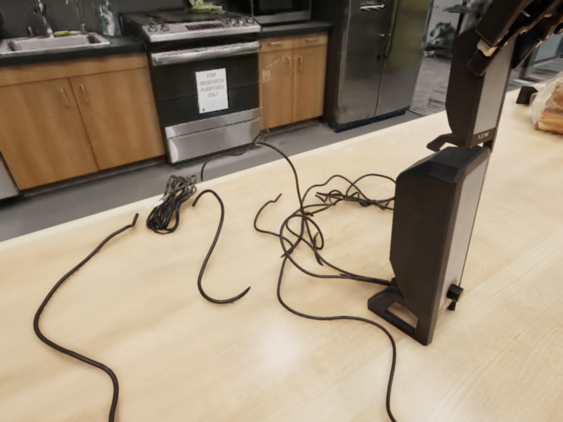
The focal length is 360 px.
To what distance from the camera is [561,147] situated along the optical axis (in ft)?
2.172

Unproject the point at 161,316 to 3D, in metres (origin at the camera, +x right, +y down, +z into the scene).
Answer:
(-0.116, 0.102, 0.347)

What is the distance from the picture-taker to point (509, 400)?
0.283m

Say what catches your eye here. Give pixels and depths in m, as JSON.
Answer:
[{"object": "black cable", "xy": [330, 318], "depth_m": 0.342}]

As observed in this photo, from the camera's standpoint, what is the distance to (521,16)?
360 millimetres

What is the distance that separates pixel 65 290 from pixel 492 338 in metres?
0.423

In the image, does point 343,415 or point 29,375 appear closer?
point 343,415

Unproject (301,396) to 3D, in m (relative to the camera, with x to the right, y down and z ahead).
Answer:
(0.016, 0.148, 0.284)

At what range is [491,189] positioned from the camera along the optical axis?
0.540 meters

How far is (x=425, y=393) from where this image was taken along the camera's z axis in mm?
287

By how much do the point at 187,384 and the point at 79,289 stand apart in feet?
0.552

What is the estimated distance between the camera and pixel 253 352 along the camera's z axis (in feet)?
1.035

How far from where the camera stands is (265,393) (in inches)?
11.25

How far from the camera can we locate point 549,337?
330 mm

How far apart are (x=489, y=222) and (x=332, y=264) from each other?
0.760 feet

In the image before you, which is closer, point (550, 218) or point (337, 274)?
point (337, 274)

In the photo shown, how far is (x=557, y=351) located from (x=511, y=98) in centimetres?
77.6

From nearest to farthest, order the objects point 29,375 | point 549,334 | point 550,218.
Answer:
point 29,375, point 549,334, point 550,218
